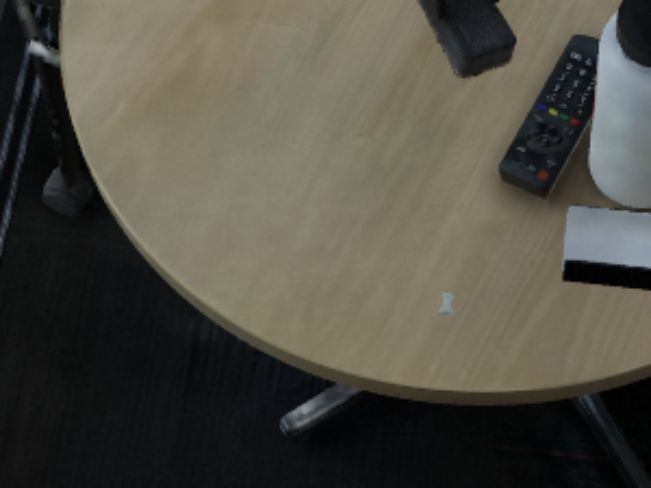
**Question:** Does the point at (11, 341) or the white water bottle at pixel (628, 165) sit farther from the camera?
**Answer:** The point at (11, 341)

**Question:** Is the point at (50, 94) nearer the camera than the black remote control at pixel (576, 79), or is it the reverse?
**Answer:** The black remote control at pixel (576, 79)

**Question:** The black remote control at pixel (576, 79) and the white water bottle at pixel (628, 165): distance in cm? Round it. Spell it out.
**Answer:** Thirteen centimetres

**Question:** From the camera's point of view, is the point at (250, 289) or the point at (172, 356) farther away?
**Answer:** The point at (172, 356)

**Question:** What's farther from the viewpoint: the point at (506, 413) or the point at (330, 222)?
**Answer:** The point at (506, 413)

